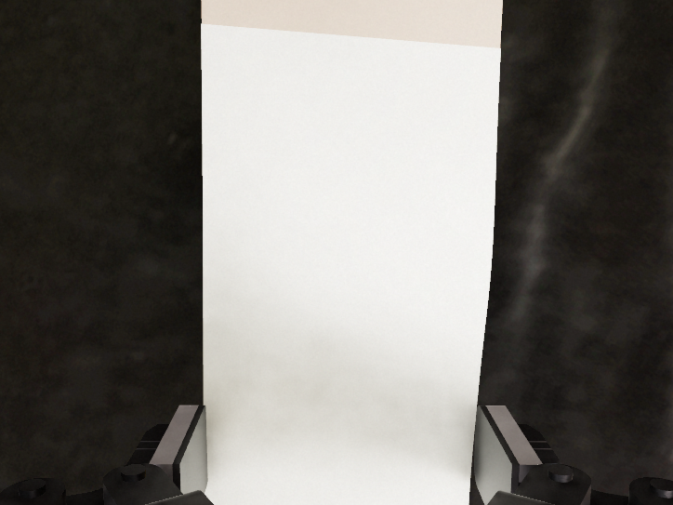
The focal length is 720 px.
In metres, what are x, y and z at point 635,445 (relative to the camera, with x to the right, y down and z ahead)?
(0.104, 0.067, 0.254)

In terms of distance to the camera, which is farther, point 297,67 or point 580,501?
point 297,67

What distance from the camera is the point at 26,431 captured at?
0.814 feet

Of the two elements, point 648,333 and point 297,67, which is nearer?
point 297,67

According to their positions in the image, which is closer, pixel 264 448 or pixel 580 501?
pixel 580 501

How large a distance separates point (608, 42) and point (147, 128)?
0.495 feet

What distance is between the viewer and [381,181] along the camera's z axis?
0.585 ft

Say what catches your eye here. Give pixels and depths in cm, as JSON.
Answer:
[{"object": "bookmark", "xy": [358, 210], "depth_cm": 17.9}]

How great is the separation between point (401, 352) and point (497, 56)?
77 millimetres

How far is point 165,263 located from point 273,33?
0.098 meters

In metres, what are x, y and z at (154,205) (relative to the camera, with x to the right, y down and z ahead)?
(-0.060, -0.015, 0.238)

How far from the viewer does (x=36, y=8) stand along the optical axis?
0.747 ft

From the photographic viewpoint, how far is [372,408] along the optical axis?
18.8cm

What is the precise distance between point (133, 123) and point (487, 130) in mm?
118

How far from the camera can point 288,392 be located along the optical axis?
7.36 inches

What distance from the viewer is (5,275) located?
240 mm

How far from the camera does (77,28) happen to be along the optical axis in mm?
229

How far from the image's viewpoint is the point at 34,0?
0.746 ft
